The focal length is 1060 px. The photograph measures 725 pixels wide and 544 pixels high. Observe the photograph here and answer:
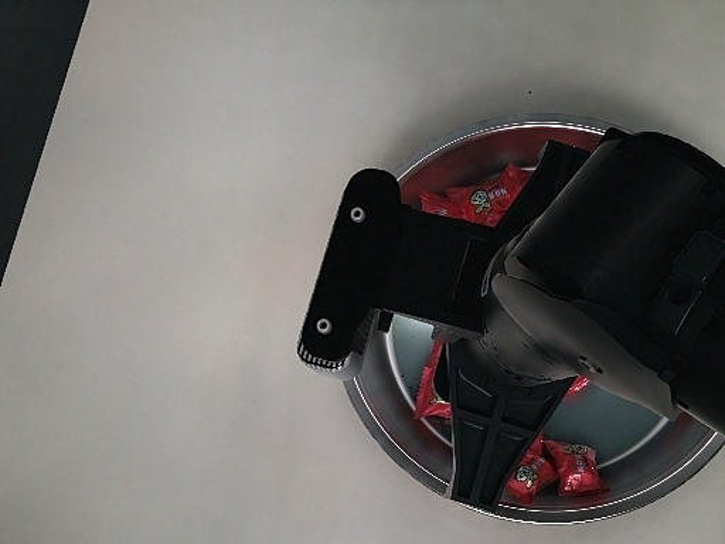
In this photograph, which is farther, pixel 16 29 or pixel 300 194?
pixel 16 29

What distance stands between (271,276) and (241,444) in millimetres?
101

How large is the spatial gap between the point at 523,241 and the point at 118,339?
1.236ft

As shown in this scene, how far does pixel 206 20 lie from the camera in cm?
69.6

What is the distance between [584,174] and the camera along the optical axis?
0.309 metres

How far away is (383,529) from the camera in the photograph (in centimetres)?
57.8

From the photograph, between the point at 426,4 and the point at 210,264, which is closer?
the point at 210,264

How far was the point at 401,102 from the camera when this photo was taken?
66.2 centimetres

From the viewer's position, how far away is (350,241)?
0.419 meters

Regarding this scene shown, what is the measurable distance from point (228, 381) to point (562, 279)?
13.90 inches

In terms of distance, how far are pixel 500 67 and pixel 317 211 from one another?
14.8cm

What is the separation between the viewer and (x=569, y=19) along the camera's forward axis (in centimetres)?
66.9

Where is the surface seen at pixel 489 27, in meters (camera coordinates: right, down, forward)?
(0.081, -0.156, 0.673)

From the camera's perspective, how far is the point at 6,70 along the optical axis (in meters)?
1.195

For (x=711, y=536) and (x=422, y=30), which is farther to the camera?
(x=422, y=30)

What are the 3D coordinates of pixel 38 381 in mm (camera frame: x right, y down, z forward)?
(-192, 65, 625)

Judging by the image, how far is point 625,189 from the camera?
295 mm

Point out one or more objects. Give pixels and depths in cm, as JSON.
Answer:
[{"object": "red candy", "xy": [584, 482], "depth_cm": 55.5}]
